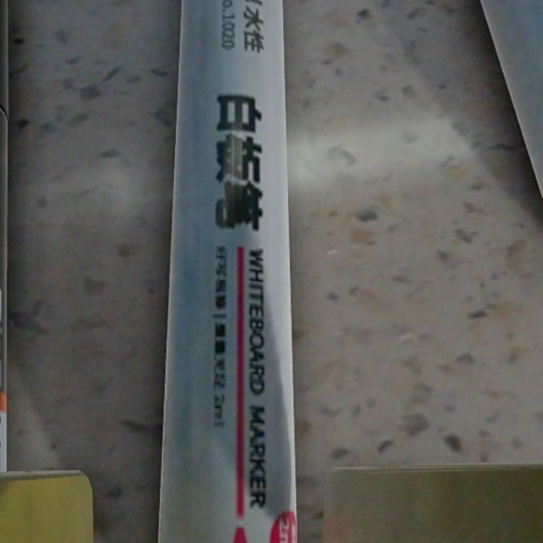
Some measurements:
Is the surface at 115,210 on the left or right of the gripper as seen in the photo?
left
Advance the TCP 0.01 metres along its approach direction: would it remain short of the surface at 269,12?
Yes
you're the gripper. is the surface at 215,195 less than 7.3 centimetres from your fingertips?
Yes
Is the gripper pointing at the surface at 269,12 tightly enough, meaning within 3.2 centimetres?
No
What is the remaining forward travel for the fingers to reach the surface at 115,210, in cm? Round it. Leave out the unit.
3
